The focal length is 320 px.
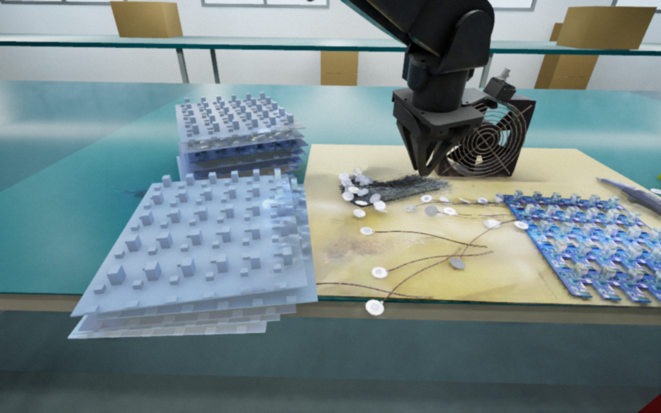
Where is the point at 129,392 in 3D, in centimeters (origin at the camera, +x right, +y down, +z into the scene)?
(-59.1, 54.5, 94.7)

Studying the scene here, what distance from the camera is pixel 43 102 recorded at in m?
0.906

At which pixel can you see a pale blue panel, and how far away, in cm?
[208, 238], 28.0 cm

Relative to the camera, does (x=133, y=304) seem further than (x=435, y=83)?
No

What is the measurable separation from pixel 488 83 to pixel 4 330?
5.340ft

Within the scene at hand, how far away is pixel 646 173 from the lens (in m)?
0.538

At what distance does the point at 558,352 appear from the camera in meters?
1.075

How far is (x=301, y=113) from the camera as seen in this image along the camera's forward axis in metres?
0.839

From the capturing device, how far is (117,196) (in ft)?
1.479

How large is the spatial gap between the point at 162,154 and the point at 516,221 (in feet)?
1.887

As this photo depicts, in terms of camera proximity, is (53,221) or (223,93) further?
(223,93)

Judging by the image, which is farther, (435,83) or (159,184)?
(159,184)

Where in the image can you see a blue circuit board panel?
(588,219)

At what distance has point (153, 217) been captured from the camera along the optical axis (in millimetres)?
302

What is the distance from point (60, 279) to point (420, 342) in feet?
3.446

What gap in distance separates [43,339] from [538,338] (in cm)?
169.9

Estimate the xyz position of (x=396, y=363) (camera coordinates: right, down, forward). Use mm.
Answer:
(212, 504, 1034)

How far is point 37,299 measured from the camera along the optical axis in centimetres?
30.9

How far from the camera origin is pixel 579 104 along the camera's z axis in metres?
0.965
